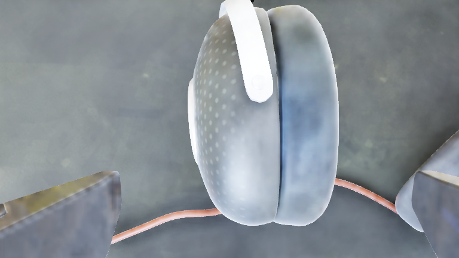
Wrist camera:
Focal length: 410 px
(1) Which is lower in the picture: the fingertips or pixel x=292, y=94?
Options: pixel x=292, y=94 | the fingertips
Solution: the fingertips
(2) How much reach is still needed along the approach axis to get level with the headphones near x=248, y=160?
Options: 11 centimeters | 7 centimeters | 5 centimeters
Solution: 5 centimeters
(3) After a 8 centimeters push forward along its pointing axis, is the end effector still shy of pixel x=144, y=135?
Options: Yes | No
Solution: Yes
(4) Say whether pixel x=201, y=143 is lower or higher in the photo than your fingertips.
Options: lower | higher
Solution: higher
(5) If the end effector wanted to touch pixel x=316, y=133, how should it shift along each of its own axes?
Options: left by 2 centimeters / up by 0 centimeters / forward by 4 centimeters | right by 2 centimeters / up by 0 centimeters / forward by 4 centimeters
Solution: right by 2 centimeters / up by 0 centimeters / forward by 4 centimeters
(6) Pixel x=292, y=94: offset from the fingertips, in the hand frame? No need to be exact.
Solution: Right by 1 centimeter / up by 2 centimeters / forward by 5 centimeters
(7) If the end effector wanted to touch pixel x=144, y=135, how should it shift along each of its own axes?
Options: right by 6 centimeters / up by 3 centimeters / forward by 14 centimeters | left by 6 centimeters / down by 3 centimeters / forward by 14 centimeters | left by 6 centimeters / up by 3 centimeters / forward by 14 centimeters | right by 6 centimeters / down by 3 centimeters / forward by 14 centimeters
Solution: left by 6 centimeters / down by 3 centimeters / forward by 14 centimeters
